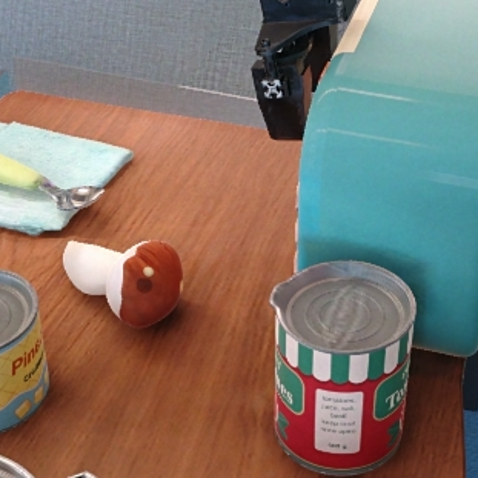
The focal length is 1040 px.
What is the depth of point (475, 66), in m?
0.540
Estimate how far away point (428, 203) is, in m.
0.508
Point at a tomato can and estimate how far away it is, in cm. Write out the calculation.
Position in the image: (323, 400)
Edge pixels: (275, 371), (408, 365)
Size in pixels = sqrt((408 - 275)^2 + (371 - 365)^2) = 133 px
Real size ≈ 6.4 cm
Depth = focal length * real size / size in pixels = 1040 * 6.4 / 133 = 50.0 cm
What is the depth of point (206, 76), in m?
0.862
